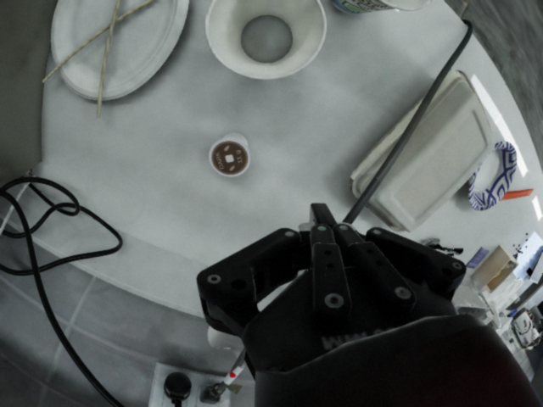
Given 60 cm, is the coffee pod at 225,158 nearer the camera than that? Return JSON.
Answer: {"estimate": true}
Given 43 cm, is the round plug at 173,381 nearer the camera than that? Return JSON.
Answer: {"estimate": true}
Given 30 cm, is the point at 457,236 nearer the camera than that? Return JSON.
Answer: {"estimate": false}
Given 96 cm, is the light wooden box at 506,259 nearer the camera than that? Return JSON.
Answer: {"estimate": true}
Given 14 cm, is the point at 17,277 nearer the camera than that? Return JSON.
Answer: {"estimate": false}
Given 57 cm, is the point at 320,184 nearer the camera than that? Return JSON.
Answer: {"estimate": true}
Please verify whether the lens is less than 20 cm from the point at 514,246. Return JSON.
Answer: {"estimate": false}
How far from the camera would you say the point at 342,187 is, in centimetres? No need to be exact. Return JSON.
Answer: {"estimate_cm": 34}
